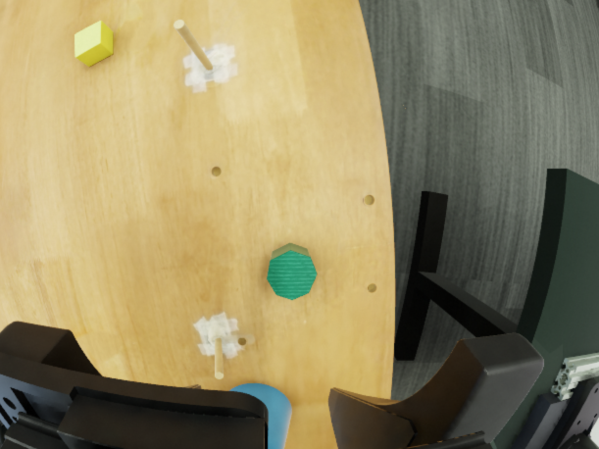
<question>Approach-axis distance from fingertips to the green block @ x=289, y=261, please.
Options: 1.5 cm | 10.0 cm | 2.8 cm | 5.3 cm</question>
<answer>10.0 cm</answer>
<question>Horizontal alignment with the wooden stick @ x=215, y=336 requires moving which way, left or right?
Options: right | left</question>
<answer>left</answer>
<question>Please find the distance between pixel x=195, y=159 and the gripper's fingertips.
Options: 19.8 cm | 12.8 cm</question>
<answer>19.8 cm</answer>
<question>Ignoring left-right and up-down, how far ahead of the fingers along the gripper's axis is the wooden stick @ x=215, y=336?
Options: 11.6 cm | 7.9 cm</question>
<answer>11.6 cm</answer>
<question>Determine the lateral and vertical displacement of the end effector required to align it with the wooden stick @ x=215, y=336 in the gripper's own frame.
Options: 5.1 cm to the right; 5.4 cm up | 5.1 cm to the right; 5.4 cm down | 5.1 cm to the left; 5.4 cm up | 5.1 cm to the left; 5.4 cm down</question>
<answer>5.1 cm to the left; 5.4 cm down</answer>
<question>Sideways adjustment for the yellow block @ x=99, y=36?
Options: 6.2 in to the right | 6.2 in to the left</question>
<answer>6.2 in to the left</answer>
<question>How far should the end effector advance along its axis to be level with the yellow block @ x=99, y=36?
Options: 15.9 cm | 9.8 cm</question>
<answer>15.9 cm</answer>
